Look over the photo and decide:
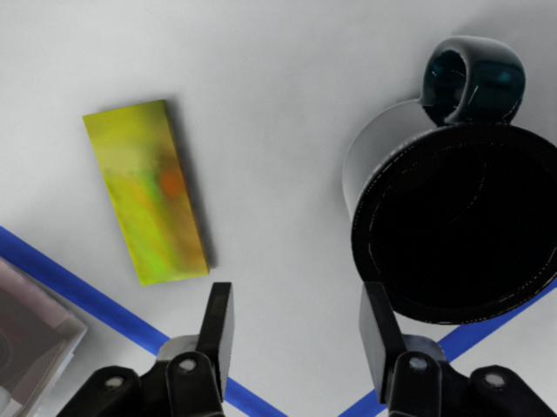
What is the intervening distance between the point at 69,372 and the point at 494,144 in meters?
0.366

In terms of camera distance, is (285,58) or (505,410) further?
(285,58)

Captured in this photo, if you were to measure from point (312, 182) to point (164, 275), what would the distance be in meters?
0.125

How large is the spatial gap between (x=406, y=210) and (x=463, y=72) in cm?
8.9

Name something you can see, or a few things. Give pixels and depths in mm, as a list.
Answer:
- yellow block (144,196): 283 mm
- dark mug (426,233): 285 mm

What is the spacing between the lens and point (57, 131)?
281 mm

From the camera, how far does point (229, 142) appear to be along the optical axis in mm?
281

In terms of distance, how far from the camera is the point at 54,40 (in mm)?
258

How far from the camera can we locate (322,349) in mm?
348

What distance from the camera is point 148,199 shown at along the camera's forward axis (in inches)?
11.19

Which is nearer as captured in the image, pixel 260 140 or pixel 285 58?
pixel 285 58

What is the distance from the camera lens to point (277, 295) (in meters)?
0.328

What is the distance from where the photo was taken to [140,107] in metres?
0.259

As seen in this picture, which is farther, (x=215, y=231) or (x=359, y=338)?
(x=359, y=338)

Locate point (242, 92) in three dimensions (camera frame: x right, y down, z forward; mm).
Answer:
(-22, -72, 267)

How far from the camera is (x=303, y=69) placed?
0.855 ft

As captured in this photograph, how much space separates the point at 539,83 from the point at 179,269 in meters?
0.259

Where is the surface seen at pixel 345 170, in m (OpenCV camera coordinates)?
(0.041, -0.023, 0.262)
